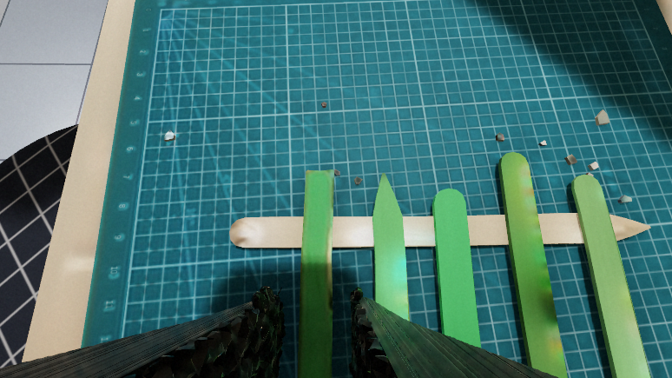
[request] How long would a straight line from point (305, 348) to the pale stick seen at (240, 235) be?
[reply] Roughly 1.5 inches.
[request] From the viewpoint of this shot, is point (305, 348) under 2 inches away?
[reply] no
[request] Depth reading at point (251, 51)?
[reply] Depth: 4.9 inches.
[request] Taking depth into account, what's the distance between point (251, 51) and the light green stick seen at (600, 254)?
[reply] Roughly 5.5 inches in a straight line.
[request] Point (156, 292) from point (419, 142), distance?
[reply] Roughly 3.8 inches.
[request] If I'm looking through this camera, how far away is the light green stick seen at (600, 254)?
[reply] Estimated at 4.0 inches.
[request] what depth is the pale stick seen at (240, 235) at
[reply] Close to 4.1 inches.
